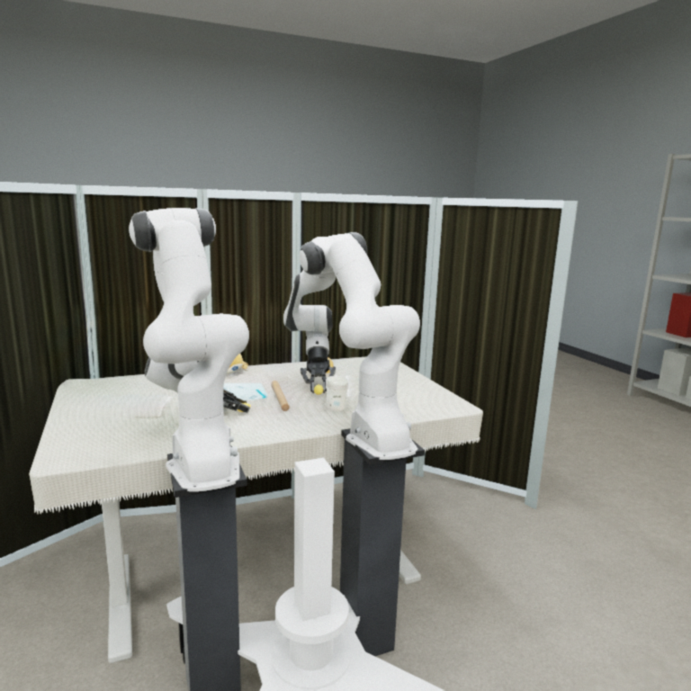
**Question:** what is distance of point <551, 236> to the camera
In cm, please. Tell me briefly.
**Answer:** Its depth is about 233 centimeters.

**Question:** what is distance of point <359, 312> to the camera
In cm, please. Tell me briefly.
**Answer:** Its depth is about 144 centimeters.

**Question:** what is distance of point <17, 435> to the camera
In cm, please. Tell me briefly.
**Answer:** Its depth is about 201 centimeters.

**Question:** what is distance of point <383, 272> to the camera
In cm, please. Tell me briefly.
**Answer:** Its depth is about 253 centimeters.

